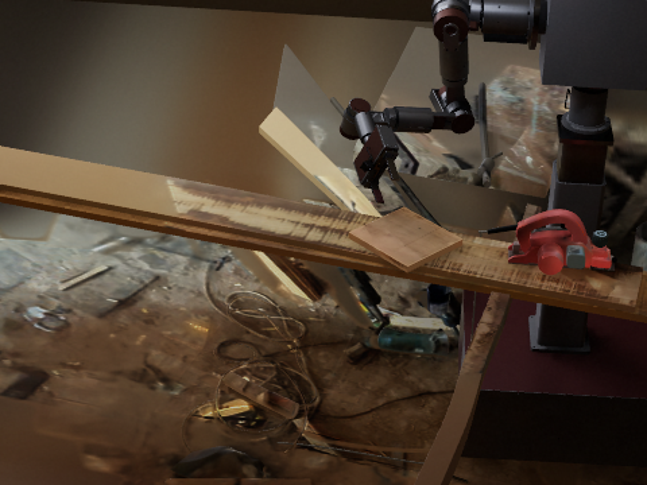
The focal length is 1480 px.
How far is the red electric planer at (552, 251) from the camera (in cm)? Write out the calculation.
True span ≈ 16.2 cm
Endpoints: (551, 210), (553, 274)
Apparent span = √((553 - 551)² + (274 - 210)²) = 64 px
Distance from the camera = focal length × true span / apparent span = 1480 × 16.2 / 64 = 374.6 cm
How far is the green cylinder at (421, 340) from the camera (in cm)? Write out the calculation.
True span ≈ 23.1 cm
Endpoints: (379, 336), (448, 343)
Apparent span = √((448 - 379)² + (343 - 336)²) = 69 px
Distance from the camera = focal length × true span / apparent span = 1480 × 23.1 / 69 = 495.5 cm
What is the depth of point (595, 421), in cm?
430.7
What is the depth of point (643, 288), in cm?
377.6
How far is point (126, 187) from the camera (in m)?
4.020
